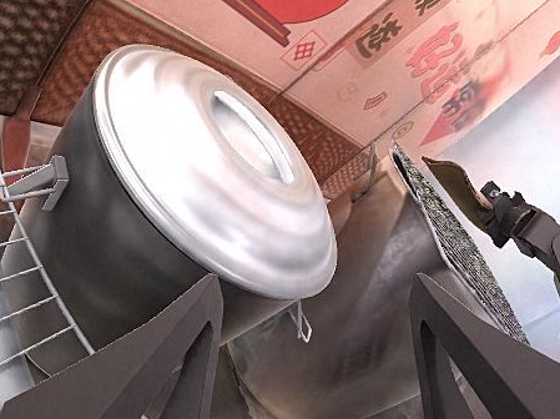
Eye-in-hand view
<question>In image terms, is the spot at column 238, row 282 left of the end effector? (yes/no)</question>
<answer>yes</answer>
<question>Distance and direction, both horizontal and vertical, from the gripper's aim to the spot at column 150, row 129? Use metres.</question>
<answer>left 0.120 m and up 0.000 m</answer>
<question>Would the gripper still be short of the spot at column 150, row 129 after advancing 0.1 m in the direction it points? (yes/no)</question>
<answer>yes</answer>
<question>how far till the fingertips are even with the spot at column 23, row 181
Use metres.</question>
<answer>0.117 m</answer>
